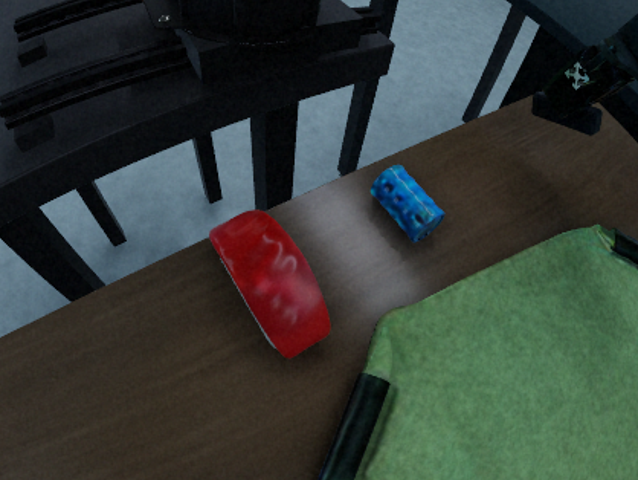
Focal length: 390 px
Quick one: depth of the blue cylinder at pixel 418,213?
7.2 inches
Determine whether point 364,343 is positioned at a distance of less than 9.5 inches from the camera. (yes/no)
yes
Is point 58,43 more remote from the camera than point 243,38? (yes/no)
yes
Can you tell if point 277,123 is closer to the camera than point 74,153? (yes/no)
no
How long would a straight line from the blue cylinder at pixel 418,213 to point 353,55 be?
8.0 inches
